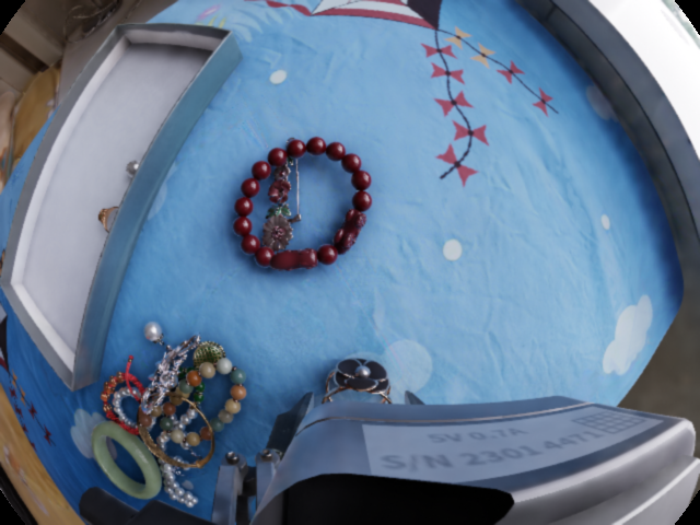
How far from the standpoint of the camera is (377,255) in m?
0.17

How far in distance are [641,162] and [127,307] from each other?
19.43 inches

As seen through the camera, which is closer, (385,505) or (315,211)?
(385,505)

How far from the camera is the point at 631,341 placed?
16.8cm

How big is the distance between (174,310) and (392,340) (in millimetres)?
147

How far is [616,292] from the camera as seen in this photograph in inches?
6.71

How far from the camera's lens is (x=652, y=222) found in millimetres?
174

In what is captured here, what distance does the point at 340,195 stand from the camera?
6.86 inches

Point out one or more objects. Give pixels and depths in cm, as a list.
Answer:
- silver brooch (170, 377): 14.4 cm
- flower brooch (276, 230): 16.5 cm
- white pearl necklace (191, 500): 15.5 cm
- dark red bead bracelet (352, 167): 15.9 cm
- shallow tray box (47, 245): 17.1 cm
- multicolour bead bracelet (203, 370): 15.0 cm

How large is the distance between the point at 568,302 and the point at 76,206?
419 mm

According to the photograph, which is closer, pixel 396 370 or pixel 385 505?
pixel 385 505

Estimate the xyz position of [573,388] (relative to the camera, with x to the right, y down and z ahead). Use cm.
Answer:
(18.0, 10.2, 16.7)

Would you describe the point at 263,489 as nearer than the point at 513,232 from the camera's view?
Yes

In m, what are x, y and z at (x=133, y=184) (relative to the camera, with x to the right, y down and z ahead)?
(-0.139, -0.050, 0.144)

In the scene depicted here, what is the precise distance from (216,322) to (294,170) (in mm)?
111

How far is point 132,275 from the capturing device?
0.17 meters

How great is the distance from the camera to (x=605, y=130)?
179 mm

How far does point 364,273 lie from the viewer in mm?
172
